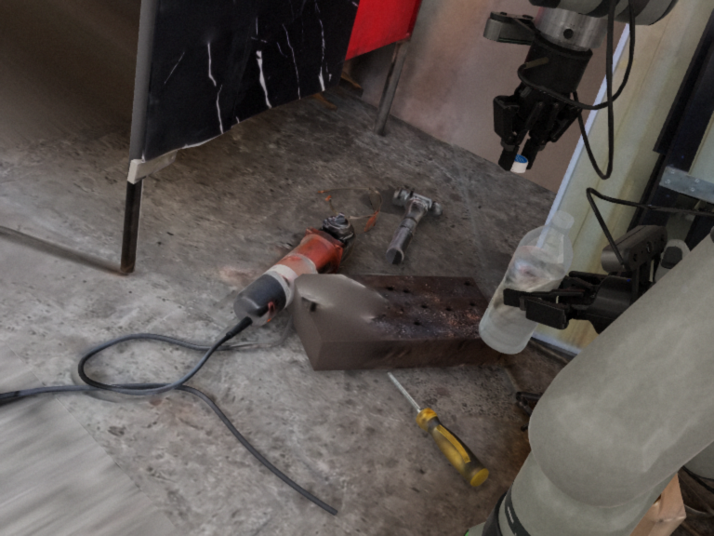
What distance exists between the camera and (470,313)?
1.21 meters

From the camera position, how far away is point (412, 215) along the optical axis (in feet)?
4.76

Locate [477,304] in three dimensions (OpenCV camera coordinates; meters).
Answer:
(0.188, 0.057, 1.227)

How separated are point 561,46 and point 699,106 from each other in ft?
0.88

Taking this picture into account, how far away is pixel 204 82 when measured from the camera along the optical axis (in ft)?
3.51

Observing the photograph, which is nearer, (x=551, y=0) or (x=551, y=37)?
(x=551, y=0)

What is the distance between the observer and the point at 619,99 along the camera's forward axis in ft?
3.92

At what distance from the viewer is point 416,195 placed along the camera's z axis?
1503mm

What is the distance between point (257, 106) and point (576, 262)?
560 millimetres

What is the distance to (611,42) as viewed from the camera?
78.3 cm

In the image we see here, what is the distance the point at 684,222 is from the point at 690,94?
0.20 metres

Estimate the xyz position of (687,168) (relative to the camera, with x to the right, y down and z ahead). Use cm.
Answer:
(46.8, -14.0, 110.9)

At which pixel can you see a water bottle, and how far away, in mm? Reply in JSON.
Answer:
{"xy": [506, 326], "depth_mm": 1047}

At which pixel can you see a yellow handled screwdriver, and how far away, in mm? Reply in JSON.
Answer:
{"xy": [468, 470], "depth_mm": 987}

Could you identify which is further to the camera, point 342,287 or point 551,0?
point 342,287

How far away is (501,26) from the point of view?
1007 millimetres

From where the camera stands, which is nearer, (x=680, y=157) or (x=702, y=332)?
(x=702, y=332)

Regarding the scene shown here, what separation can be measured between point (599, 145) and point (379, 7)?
0.49 metres

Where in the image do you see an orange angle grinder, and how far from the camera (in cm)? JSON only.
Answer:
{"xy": [313, 251], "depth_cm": 121.6}

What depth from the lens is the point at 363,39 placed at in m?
1.43

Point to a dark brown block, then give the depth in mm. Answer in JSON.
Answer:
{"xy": [384, 325], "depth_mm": 1127}
